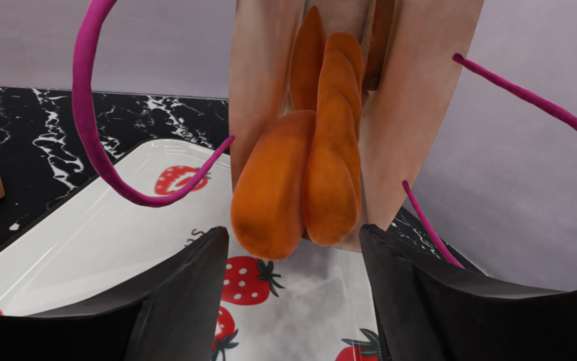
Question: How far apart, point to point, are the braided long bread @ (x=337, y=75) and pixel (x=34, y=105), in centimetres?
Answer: 36.1 centimetres

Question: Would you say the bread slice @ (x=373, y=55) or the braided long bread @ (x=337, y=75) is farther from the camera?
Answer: the bread slice

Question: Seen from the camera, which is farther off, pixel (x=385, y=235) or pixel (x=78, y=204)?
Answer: pixel (x=78, y=204)

